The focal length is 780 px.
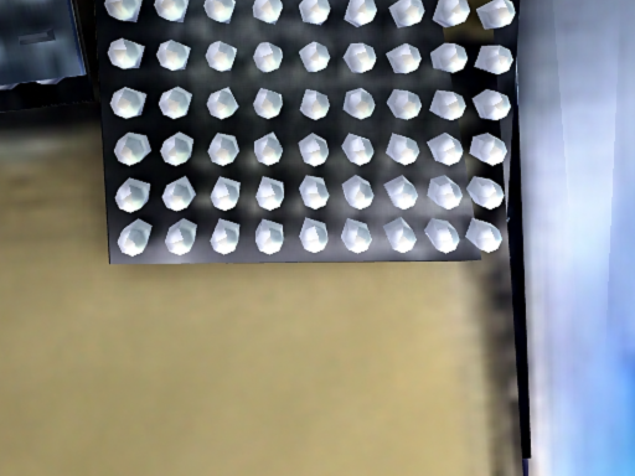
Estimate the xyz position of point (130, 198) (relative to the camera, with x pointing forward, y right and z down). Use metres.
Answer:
(0.122, -0.029, -0.006)

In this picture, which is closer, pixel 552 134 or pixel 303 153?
pixel 303 153

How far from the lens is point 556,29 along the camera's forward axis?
13.9 centimetres

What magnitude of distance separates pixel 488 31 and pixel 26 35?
7.0 cm

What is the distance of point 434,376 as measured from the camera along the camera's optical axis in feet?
0.466

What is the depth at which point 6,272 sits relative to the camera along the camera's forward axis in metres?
0.138

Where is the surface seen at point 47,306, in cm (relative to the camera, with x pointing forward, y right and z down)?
(14.0, -4.8, 1.2)

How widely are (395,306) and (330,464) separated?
3.3cm

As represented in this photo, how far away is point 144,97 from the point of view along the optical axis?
0.409 ft

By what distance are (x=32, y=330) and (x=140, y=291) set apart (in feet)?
0.068

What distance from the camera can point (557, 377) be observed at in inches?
6.13

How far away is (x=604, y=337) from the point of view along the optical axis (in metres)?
0.153

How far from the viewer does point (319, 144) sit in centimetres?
12.3

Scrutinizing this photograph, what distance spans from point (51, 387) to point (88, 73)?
5.8 centimetres

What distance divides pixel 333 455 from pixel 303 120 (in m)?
0.063

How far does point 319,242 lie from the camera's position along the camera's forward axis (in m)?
0.126

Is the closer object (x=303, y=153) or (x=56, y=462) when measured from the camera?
(x=303, y=153)

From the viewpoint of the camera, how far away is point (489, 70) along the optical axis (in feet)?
0.400

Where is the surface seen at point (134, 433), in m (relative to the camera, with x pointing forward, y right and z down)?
(0.146, -0.034, 0.036)

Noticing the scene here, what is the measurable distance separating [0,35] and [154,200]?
3.6 centimetres
